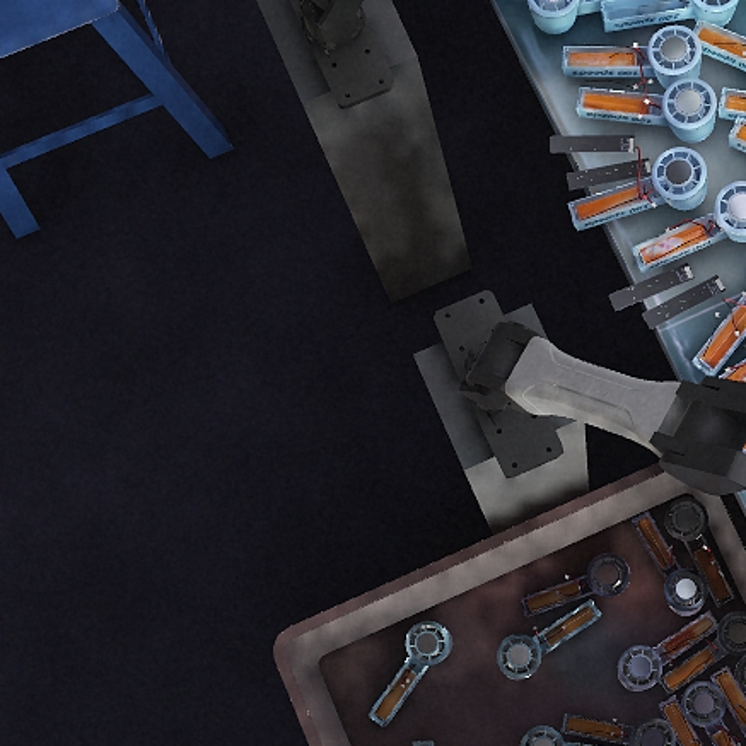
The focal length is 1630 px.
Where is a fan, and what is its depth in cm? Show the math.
Pixel: (422, 637)
Edges: (372, 707), (443, 626)
Span in pixels = sqrt((443 - 372)^2 + (707 - 626)^2) = 108 px
True span: about 14.6 cm
Distance = focal length * true span / span in pixels = 1630 * 14.6 / 108 = 220.4 cm
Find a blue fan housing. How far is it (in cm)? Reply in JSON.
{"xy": [731, 205], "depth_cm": 174.0}
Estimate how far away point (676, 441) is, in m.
1.45
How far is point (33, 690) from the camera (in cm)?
244.6
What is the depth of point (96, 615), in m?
2.47
